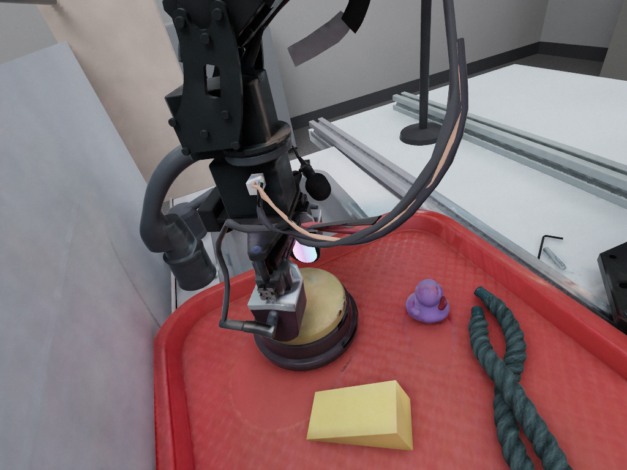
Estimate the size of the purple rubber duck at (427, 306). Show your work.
Actual size ≈ 3.2 cm
Endpoints: (417, 320), (442, 287)
Size in pixels = √((442 - 417)² + (320 - 287)²) = 41 px
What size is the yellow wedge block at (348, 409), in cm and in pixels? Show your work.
Actual size ≈ 6.4 cm
Endpoints: (312, 406), (410, 416)
Size in pixels = √((410 - 312)² + (416 - 406)²) = 99 px
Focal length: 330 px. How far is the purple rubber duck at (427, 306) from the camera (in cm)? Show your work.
Depth = focal length · actual size / size in pixels = 330 · 3.2 / 41 = 25.8 cm
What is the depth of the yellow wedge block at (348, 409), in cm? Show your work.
Depth = focal length · actual size / size in pixels = 330 · 6.4 / 99 = 21.3 cm
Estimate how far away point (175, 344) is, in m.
0.282
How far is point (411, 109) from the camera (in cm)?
64.9
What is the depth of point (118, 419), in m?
0.185
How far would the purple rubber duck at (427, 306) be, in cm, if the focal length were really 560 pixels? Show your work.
Depth = focal length · actual size / size in pixels = 560 · 3.2 / 41 = 43.7 cm
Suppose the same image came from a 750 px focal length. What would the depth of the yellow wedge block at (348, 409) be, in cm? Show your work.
Depth = focal length · actual size / size in pixels = 750 · 6.4 / 99 = 48.5 cm
